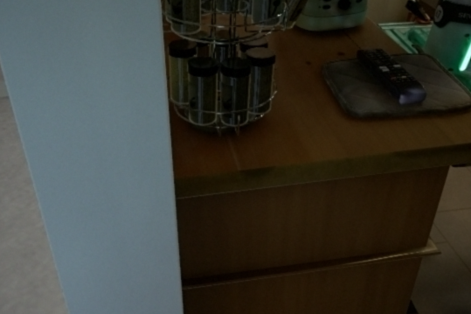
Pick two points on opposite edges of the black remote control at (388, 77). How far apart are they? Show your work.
Actual size ≈ 5.0 cm
Endpoints: (381, 85), (401, 65)
Apparent size = √((401 − 381)² + (85 − 65)²) = 28 px
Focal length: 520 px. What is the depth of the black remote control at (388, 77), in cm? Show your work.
Depth = focal length × actual size ÷ apparent size = 520 × 5.0 ÷ 28 = 92.9 cm
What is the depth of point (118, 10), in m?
0.432
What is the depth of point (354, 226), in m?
0.885
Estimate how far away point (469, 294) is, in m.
1.636
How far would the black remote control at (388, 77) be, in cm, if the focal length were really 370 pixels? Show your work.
Depth = focal length × actual size ÷ apparent size = 370 × 5.0 ÷ 28 = 66.1 cm
